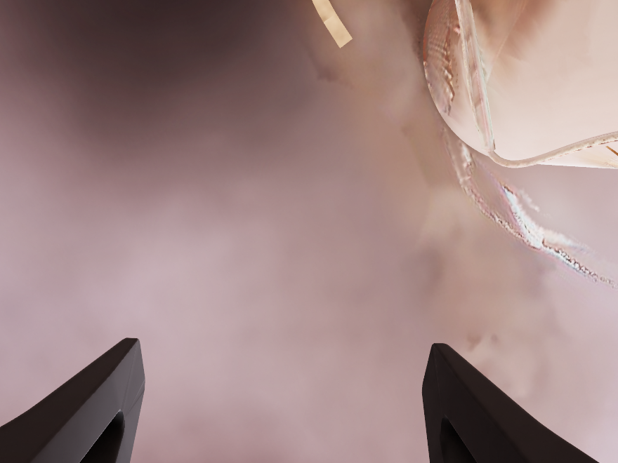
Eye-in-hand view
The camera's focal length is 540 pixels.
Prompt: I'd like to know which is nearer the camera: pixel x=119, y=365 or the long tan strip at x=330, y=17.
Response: pixel x=119, y=365

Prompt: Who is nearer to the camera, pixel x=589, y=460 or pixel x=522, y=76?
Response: pixel x=589, y=460

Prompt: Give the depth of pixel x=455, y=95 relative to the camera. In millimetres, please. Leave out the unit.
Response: 541

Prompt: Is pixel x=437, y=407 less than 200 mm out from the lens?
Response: Yep.

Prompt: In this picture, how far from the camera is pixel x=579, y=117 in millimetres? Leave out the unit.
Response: 391

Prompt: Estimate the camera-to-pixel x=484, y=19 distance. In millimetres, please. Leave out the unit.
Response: 449

